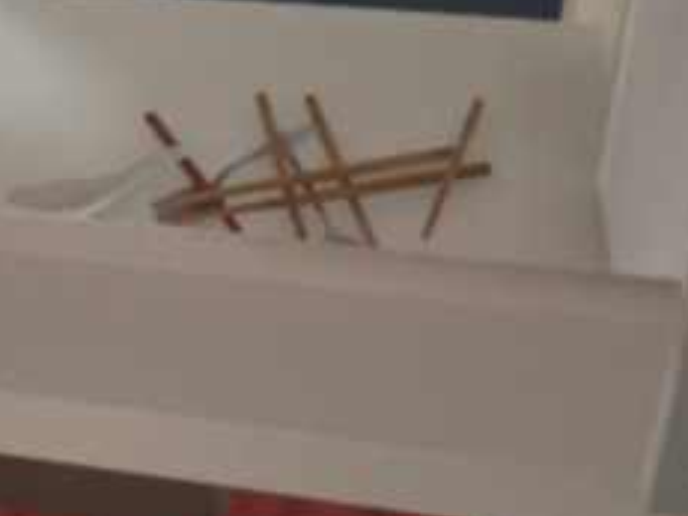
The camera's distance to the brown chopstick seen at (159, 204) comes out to 66.7 cm.
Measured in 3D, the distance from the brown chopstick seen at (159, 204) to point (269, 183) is 7.7 cm.
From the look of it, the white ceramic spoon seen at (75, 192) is 71.6 cm from the camera.
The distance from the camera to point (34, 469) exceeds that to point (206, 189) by 65.5 cm.
